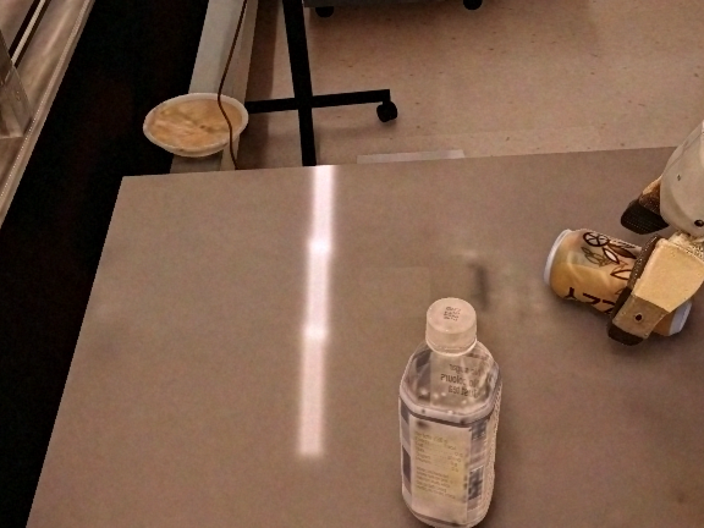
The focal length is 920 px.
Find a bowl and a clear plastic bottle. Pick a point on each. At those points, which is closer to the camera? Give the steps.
Bowl: at (169, 125), depth ≈ 184.9 cm
Clear plastic bottle: at (446, 386), depth ≈ 56.1 cm
Comparison: 56.1 < 184.9
Closer: clear plastic bottle
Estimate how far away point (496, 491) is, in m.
0.687
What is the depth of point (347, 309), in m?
0.833
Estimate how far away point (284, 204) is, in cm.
94.7
